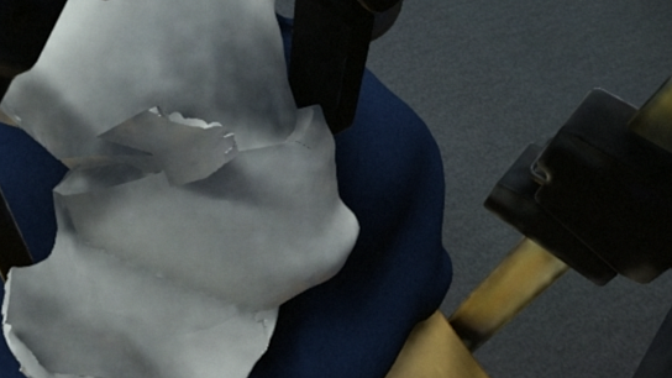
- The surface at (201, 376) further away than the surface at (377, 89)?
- No
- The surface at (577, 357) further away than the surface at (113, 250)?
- Yes
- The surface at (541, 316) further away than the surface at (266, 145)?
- Yes
